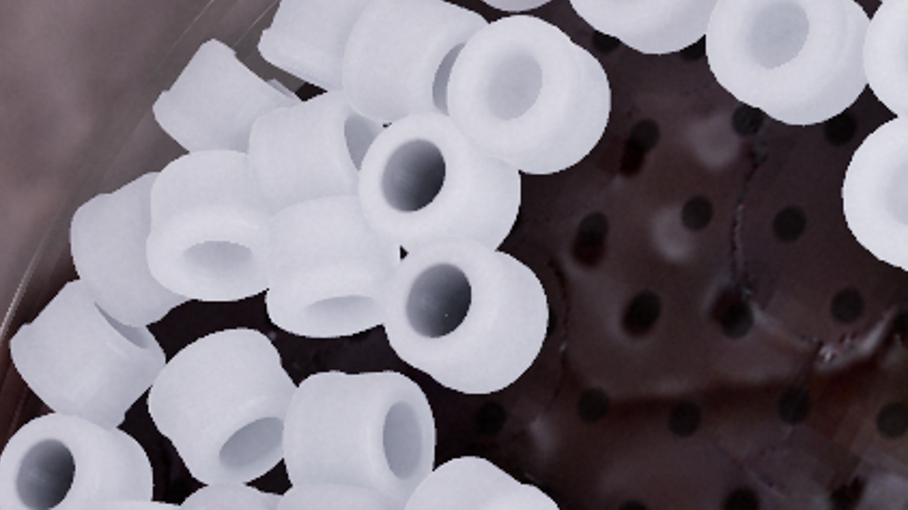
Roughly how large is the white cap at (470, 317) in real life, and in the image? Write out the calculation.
Actual span ≈ 2.7 cm
Opposite edges: (388, 284), (540, 346)
Span in the image = √((540 - 388)² + (346 - 284)²) = 164 px
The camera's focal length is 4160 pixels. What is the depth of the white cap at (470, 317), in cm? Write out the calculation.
Distance = focal length · actual span / span in the image = 4160 · 2.7 / 164 = 68.5 cm
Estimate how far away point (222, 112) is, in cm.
71.0
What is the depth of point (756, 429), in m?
0.659
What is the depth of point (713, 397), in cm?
66.5
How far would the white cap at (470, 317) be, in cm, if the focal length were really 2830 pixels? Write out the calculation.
Distance = focal length · actual span / span in the image = 2830 · 2.7 / 164 = 46.6 cm
